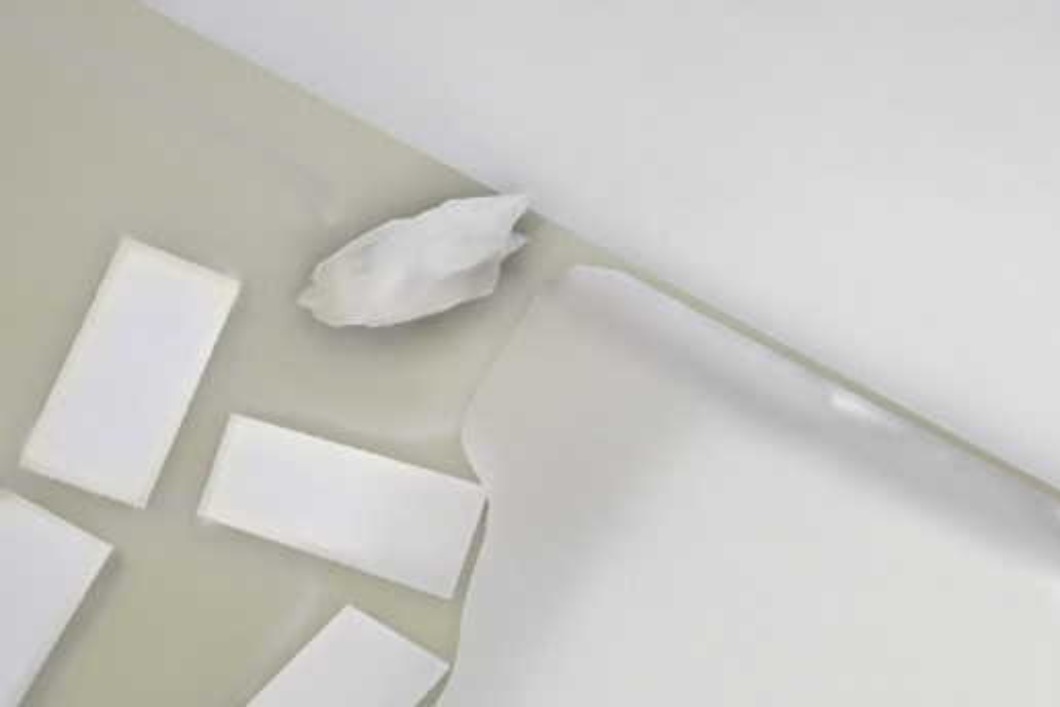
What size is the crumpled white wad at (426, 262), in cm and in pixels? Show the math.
Physical span ≈ 6.4 cm
Opposite edges: (304, 305), (514, 232)
Span in pixels = √((514 − 304)² + (305 − 232)²) = 222 px
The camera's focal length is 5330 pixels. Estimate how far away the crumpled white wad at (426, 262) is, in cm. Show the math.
Distance from the camera = focal length × physical span / span in pixels = 5330 × 6.4 / 222 = 153.7 cm
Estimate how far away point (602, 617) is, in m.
1.433
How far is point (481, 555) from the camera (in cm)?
144.1
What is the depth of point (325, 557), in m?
1.435
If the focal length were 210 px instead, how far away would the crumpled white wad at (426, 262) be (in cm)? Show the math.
Distance from the camera = focal length × physical span / span in pixels = 210 × 6.4 / 222 = 6.1 cm
